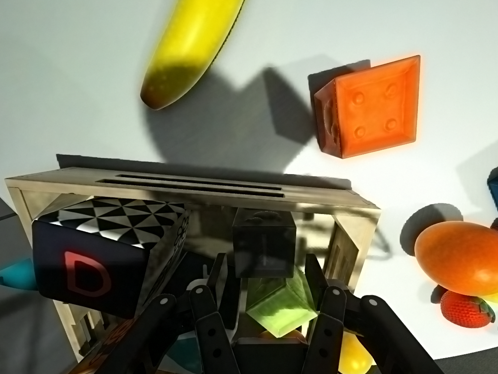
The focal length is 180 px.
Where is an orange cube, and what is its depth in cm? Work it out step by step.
Pixel: (359, 113)
Edges: (362, 69), (382, 150)
Size in pixels = √((382 − 362)² + (150 − 69)²) = 83 px
Actual size ≈ 5.5 cm
Depth = focal length × actual size / size in pixels = 180 × 5.5 / 83 = 11.9 cm
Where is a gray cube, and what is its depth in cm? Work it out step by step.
Pixel: (256, 245)
Edges: (233, 242), (295, 242)
Size in pixels = 295 − 233 = 62 px
Actual size ≈ 5.4 cm
Depth = focal length × actual size / size in pixels = 180 × 5.4 / 62 = 15.7 cm
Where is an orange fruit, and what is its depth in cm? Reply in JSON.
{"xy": [476, 271], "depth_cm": 15.3}
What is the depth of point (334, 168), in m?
0.190
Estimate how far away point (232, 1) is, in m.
0.122
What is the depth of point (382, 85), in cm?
12.0
